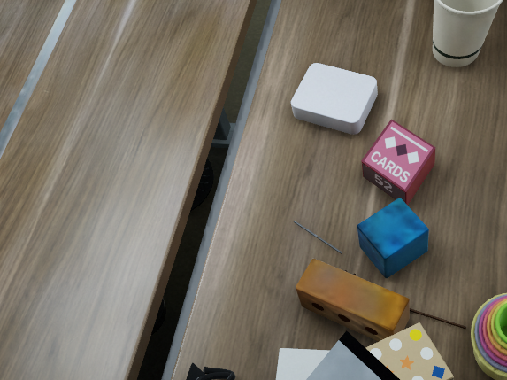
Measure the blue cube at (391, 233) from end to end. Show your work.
True size ≈ 6.7 cm
Opposite edges: (376, 211), (410, 262)
Size in the image = √((410 − 376)² + (262 − 211)²) = 61 px
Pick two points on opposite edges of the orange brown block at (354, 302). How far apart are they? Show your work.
True size ≈ 11.6 cm
Opposite edges: (300, 278), (405, 325)
Size in the image = √((405 − 300)² + (325 − 278)²) = 115 px
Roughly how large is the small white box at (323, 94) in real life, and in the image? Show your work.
True size ≈ 9.6 cm
Opposite edges: (298, 87), (371, 108)
Size in the image = √((371 − 298)² + (108 − 87)²) = 76 px
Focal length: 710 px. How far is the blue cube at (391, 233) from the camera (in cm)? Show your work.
Distance = focal length × true size / size in the image = 710 × 6.7 / 61 = 78.0 cm
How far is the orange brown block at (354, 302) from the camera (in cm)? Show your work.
Distance = focal length × true size / size in the image = 710 × 11.6 / 115 = 71.6 cm
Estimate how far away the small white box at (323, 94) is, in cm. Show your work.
Distance = focal length × true size / size in the image = 710 × 9.6 / 76 = 89.7 cm
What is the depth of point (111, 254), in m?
0.791
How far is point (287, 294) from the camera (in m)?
0.774
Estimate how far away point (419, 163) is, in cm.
79.9
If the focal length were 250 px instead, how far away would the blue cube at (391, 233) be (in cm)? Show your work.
Distance = focal length × true size / size in the image = 250 × 6.7 / 61 = 27.5 cm
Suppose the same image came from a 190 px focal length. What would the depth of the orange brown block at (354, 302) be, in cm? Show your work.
Distance = focal length × true size / size in the image = 190 × 11.6 / 115 = 19.2 cm
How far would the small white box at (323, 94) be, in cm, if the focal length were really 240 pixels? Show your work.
Distance = focal length × true size / size in the image = 240 × 9.6 / 76 = 30.3 cm
